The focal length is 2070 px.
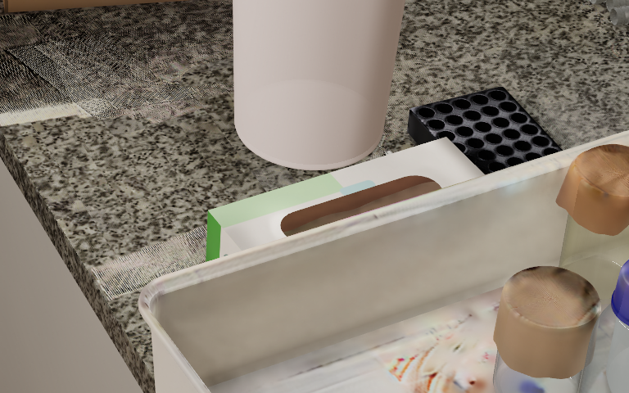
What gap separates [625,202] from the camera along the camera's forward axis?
60.13 inches

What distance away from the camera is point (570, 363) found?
145.4 cm

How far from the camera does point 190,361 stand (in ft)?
4.860

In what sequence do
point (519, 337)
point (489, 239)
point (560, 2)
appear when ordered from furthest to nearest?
point (560, 2) > point (489, 239) > point (519, 337)

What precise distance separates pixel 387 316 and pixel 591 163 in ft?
0.630

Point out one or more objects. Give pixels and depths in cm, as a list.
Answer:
- brown covered container [554,322]: 144.1 cm

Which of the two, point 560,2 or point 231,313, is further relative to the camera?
point 560,2

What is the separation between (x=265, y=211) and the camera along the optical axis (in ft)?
5.183

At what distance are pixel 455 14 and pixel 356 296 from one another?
462 millimetres

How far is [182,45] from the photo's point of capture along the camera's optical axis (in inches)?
72.72

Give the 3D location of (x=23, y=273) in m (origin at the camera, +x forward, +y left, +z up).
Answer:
(2.022, 0.284, -0.076)

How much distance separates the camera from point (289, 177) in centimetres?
170.6

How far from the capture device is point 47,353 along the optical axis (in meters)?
2.010

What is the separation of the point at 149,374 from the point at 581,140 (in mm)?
472

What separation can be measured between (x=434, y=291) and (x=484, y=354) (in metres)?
0.067

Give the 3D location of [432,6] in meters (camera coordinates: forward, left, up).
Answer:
(1.925, -0.109, 0.177)

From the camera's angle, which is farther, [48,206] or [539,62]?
[539,62]

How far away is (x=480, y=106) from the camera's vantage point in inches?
69.32
